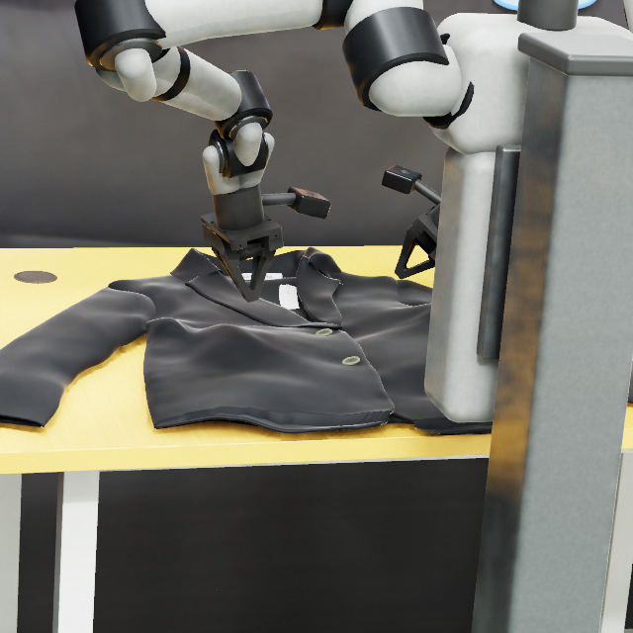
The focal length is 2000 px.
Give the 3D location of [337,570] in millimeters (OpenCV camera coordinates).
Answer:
(35, 420, 3317)

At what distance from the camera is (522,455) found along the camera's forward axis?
1951 millimetres

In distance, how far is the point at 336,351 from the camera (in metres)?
2.412

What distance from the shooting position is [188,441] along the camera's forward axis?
2168 millimetres

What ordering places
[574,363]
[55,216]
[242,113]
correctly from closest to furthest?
[574,363]
[242,113]
[55,216]

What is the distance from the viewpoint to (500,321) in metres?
2.022

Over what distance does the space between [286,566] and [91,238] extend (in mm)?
648

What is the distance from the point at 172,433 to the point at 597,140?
1.989 ft

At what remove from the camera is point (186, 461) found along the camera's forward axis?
216.2cm

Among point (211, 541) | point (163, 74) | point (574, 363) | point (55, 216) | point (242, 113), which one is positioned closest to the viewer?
point (574, 363)

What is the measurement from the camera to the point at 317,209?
7.763 ft

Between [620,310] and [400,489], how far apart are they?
1415 mm

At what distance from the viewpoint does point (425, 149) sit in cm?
309.4

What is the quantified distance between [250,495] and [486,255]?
4.252ft

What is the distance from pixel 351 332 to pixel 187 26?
679 mm

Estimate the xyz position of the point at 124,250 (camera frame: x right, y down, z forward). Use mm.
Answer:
(-278, -95, 2888)

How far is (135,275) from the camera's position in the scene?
277.0 centimetres

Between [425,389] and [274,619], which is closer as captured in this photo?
[425,389]

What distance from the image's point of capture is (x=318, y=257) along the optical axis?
272.3 centimetres

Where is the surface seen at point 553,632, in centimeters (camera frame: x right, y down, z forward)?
(23.8, 31.7, 201.1)

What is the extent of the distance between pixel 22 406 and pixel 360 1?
588mm

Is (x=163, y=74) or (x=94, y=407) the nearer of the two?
(x=163, y=74)
